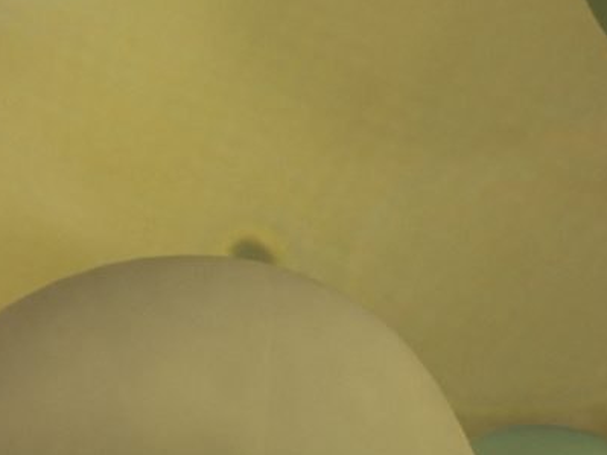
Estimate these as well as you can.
From the viewpoint of this photo, the surface at (455, 219) is 15 cm away.
From the viewpoint of this photo, the surface at (134, 162) is 14 cm away.
From the viewpoint of this photo, the surface at (311, 40) is 13 cm away.
From the viewpoint of this photo, the surface at (318, 35) is 13 cm away.
From the viewpoint of this photo, the surface at (384, 23) is 13 cm away.
From the viewpoint of this photo, the surface at (429, 55) is 13 cm away.
Along the camera's viewing axis, the surface at (330, 294) is 10 cm out.
From the surface at (330, 294) to the surface at (134, 162) it is 5 cm.
